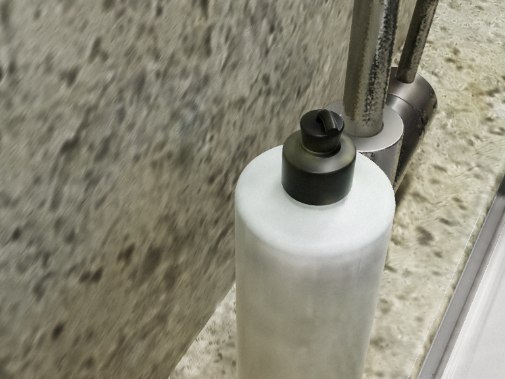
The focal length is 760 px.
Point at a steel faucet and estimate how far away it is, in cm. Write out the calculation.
Location: (367, 49)
Edge pixels: (347, 65), (390, 70)
Span in pixels = √((390 − 347)² + (70 − 65)²) = 43 px
Physical span ≈ 2.3 cm
Distance = focal length × physical span / span in pixels = 760 × 2.3 / 43 = 40.7 cm
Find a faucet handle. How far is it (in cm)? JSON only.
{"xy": [418, 33], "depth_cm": 46.2}
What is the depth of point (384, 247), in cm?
28.6
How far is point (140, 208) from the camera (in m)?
0.328
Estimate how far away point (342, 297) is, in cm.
28.6
